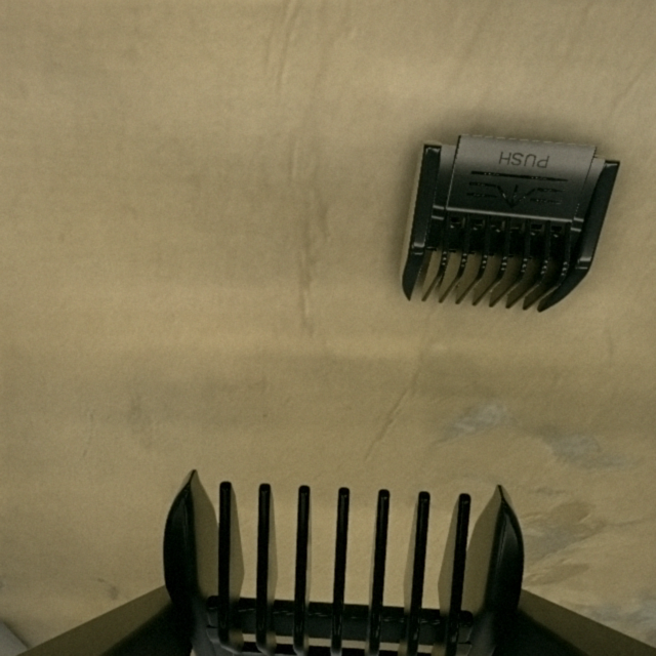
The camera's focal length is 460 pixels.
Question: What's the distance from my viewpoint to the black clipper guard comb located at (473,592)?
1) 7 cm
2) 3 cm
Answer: 1

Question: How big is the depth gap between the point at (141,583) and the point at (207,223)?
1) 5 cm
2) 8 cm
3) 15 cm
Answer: 2

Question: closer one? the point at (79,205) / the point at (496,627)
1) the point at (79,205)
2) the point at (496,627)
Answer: 2

